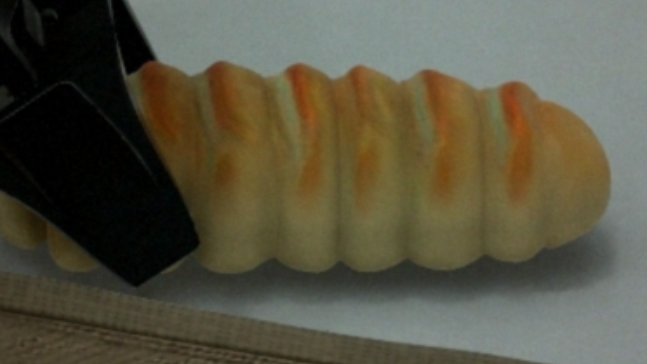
[request] Find the distance between the long bread located at x=225, y=124 and the point at x=54, y=321. Give it in inches.
[reply] 5.2
[request] How far would I have to move to get from the point at x=272, y=350 to the point at x=228, y=124 in a straight line in inches?
[reply] 5.3
[request] Compute the depth of the long bread located at x=225, y=124 in camera coordinates. Give it in inches.
[reply] 41.2
[request] What is the distance between the camera and the point at x=272, y=350 in inches?
[reply] 36.4
[request] Let me check the distance from the point at x=562, y=185 to the point at x=195, y=338. Give it in inches.
[reply] 6.3
